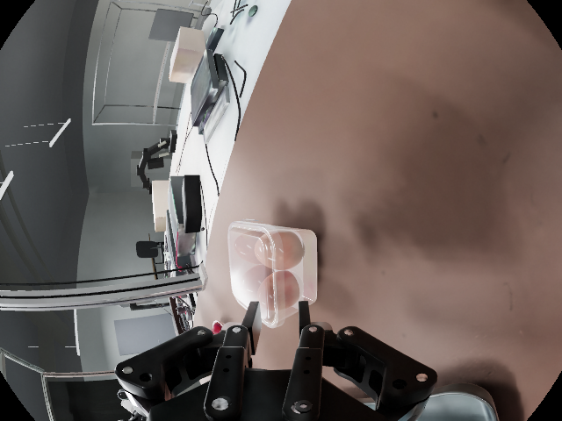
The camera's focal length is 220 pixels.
Prompt: The gripper needs to line up with the egg box lid at pixel x=255, y=250; what side-to-side move does that take (centimeters)?
Response: left by 2.3 cm

Prompt: In gripper-forward terms, how far away is the spot at x=299, y=12 from the tips (centimeters)?
Response: about 7.0 cm

Prompt: What lateral correction lines the TCP up with the flat rectangular equipment at pixel x=207, y=102 (centimeters)?
Response: left by 16.3 cm

